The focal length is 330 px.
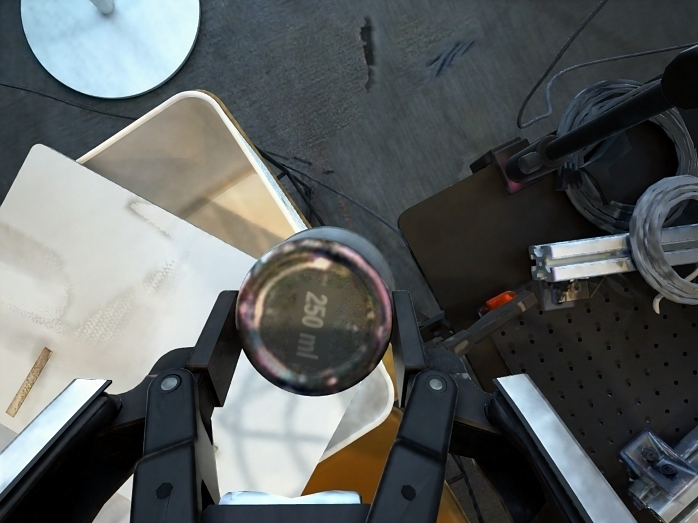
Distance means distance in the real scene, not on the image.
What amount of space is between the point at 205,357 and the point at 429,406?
65 millimetres

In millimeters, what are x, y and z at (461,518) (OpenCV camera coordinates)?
(149, 340, 434)

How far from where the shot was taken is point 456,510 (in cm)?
43.3

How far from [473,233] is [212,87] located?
1106 millimetres

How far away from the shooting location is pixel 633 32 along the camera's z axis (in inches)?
44.23

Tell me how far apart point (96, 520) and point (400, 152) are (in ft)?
3.631

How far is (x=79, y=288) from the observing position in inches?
9.57

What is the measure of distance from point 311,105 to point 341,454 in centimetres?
106.6

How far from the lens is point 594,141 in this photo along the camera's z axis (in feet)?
0.889

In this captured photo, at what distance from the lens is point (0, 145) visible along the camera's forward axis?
112.6 centimetres

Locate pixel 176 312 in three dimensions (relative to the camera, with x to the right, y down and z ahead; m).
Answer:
(-0.125, 0.037, 0.239)

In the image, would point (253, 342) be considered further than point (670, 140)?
No

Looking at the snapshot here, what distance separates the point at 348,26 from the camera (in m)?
1.122

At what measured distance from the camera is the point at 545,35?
3.685 ft

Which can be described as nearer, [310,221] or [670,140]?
[670,140]

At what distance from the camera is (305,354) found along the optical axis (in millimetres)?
114

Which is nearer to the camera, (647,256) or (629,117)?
(629,117)
